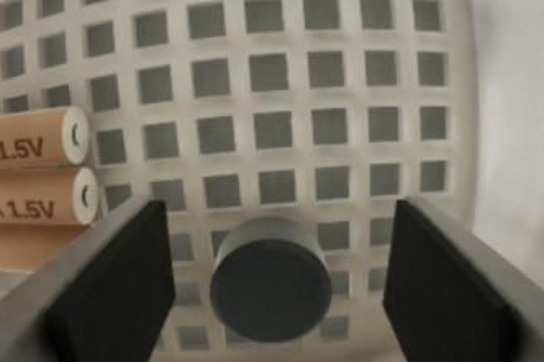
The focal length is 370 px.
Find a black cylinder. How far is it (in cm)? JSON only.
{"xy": [256, 264], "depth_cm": 7.8}
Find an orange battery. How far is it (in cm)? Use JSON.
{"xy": [49, 146], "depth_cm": 7.5}
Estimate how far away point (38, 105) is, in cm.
8.5
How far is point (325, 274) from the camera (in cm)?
8.0
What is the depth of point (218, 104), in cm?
8.6
